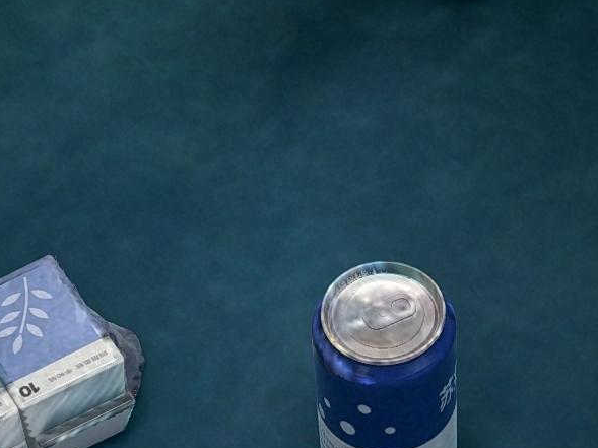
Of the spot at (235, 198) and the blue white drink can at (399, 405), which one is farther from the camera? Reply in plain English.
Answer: Seen from the camera, of the blue white drink can at (399, 405) and the spot at (235, 198) the further one is the spot at (235, 198).
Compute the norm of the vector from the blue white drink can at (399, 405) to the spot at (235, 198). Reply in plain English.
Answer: The distance separating the blue white drink can at (399, 405) and the spot at (235, 198) is roughly 0.23 m.
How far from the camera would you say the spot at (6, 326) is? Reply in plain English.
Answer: The depth of the spot at (6, 326) is 1.15 m.
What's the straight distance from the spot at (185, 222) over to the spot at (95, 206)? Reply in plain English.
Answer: The vector from the spot at (185, 222) to the spot at (95, 206) has a length of 0.05 m.
